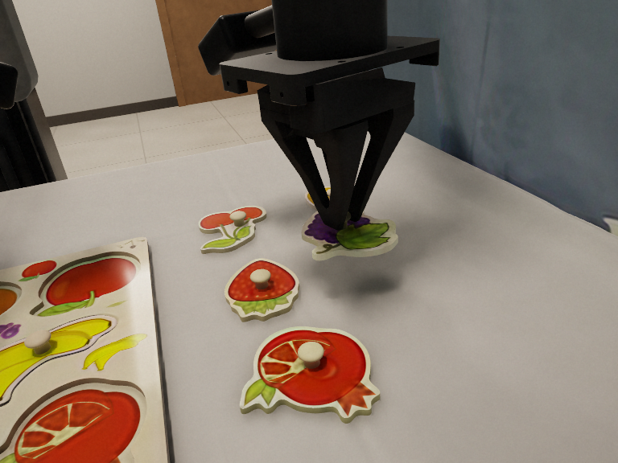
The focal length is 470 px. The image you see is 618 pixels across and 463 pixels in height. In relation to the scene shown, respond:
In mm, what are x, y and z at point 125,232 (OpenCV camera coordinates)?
(-151, 1, 387)

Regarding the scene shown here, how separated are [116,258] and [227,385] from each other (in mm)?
160

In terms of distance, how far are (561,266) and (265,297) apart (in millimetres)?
187

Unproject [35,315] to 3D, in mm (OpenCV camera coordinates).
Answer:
(-170, 52, 293)

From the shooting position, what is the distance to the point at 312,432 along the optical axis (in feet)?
0.68

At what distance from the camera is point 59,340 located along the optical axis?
0.863 ft

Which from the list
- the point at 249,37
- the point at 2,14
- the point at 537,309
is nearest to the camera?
the point at 537,309

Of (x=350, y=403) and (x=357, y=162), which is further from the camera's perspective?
(x=357, y=162)

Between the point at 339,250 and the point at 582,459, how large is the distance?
0.15 meters

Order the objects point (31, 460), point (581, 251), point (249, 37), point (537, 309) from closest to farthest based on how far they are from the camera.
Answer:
point (31, 460) → point (537, 309) → point (249, 37) → point (581, 251)

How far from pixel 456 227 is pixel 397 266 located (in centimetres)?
6.9

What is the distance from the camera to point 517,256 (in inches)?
12.24

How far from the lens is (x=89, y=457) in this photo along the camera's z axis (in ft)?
0.65

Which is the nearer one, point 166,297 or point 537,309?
point 537,309

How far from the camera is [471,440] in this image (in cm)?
19.7

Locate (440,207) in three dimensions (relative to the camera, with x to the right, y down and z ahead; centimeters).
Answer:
(10.6, -1.9, 38.0)

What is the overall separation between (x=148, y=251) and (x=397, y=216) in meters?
0.19

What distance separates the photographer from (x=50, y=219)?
1.386ft

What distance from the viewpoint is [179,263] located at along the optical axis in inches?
13.34

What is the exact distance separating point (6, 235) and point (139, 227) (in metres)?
0.12

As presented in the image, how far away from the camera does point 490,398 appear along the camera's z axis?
215 millimetres

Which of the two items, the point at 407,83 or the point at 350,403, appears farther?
the point at 407,83

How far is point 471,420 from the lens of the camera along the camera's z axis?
8.09 inches
